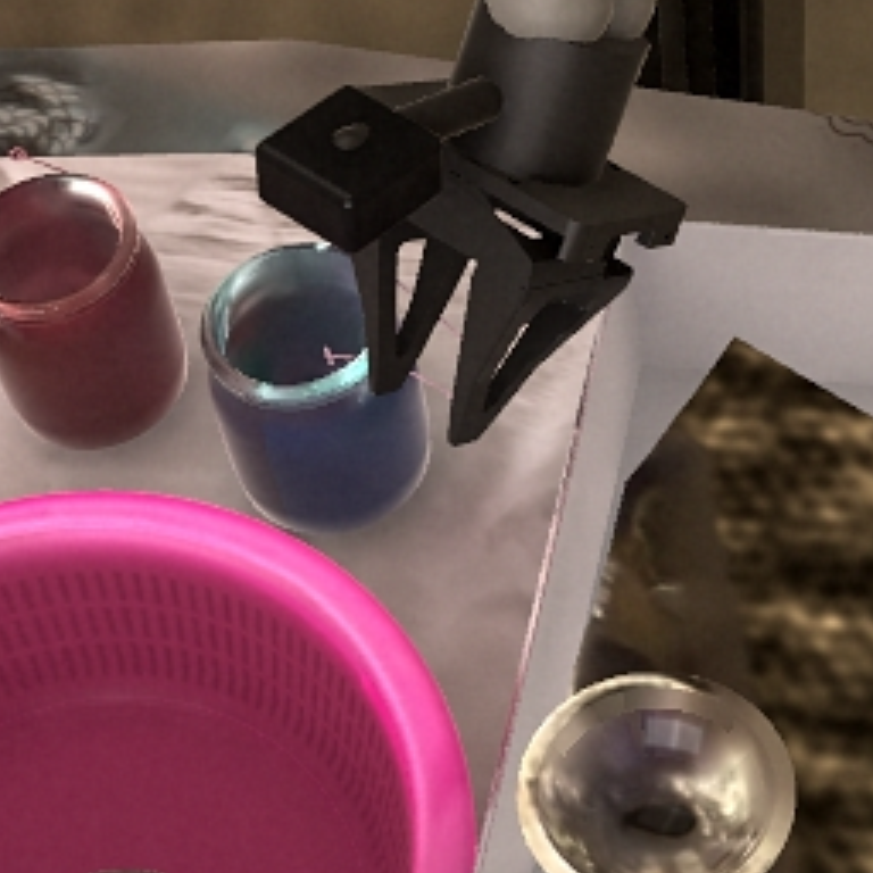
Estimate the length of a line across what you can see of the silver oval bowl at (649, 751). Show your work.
Actual size ≈ 8.6 cm
Edges: (519, 796), (793, 796)
Apparent size = 793 - 519 = 274 px
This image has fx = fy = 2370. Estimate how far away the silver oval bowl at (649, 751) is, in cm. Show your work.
Depth = focal length · actual size / apparent size = 2370 · 8.6 / 274 = 74.4 cm
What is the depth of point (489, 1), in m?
0.735
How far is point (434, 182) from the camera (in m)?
0.707
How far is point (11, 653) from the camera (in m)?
0.938
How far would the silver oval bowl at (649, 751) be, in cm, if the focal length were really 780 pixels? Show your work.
Depth = focal length · actual size / apparent size = 780 · 8.6 / 274 = 24.5 cm
